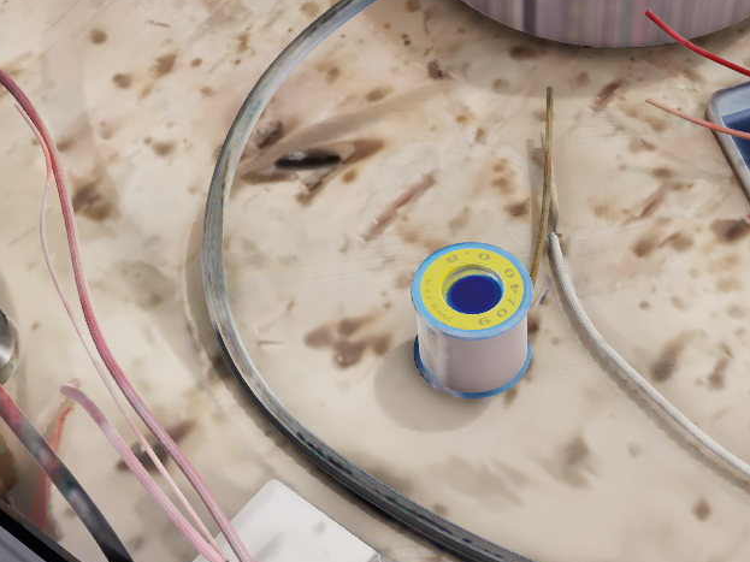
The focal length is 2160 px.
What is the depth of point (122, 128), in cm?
96.3
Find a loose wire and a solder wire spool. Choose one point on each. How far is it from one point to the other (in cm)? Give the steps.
Loose wire: at (549, 178), depth ~ 92.5 cm
Solder wire spool: at (471, 297), depth ~ 85.9 cm
Gap in the image plane ~ 6.5 cm
Depth gap = 92.5 - 85.9 = 6.6 cm
Total distance = sqrt(gap in the image plane**2 + depth gap**2) = sqrt(6.5**2 + 6.6**2) = 9.3 cm
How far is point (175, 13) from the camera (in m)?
1.002
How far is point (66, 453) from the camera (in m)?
0.866
